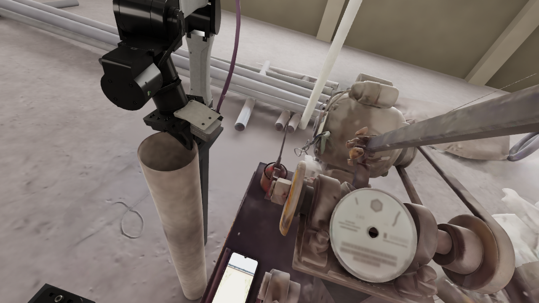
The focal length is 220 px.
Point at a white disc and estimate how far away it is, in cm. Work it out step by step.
Position in the image: (363, 254)
Edge pixels: (342, 265), (403, 204)
Size in pixels = sqrt((403 - 342)^2 + (265 - 204)^2) = 86 px
Physical size: about 12.0 cm
Depth = focal length * physical size / size in pixels = 220 * 12.0 / 86 = 30.7 cm
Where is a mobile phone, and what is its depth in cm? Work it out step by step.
Position in the image: (235, 264)
Edge pixels: (215, 275), (251, 289)
Size in pixels = sqrt((251 - 215)^2 + (289 - 275)^2) = 39 px
Physical size: about 9.0 cm
Depth = focal length * physical size / size in pixels = 220 * 9.0 / 39 = 50.8 cm
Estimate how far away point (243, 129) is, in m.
2.349
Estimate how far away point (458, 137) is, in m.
0.184
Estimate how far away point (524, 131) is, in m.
0.137
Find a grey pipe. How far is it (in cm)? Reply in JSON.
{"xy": [246, 116], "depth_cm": 240.3}
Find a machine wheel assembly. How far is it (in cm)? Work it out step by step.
Position in the image: (458, 245)
Edge pixels: (446, 268), (490, 229)
Size in pixels = sqrt((490 - 446)^2 + (268 - 229)^2) = 59 px
Physical size: about 8.1 cm
Depth = focal length * physical size / size in pixels = 220 * 8.1 / 59 = 30.2 cm
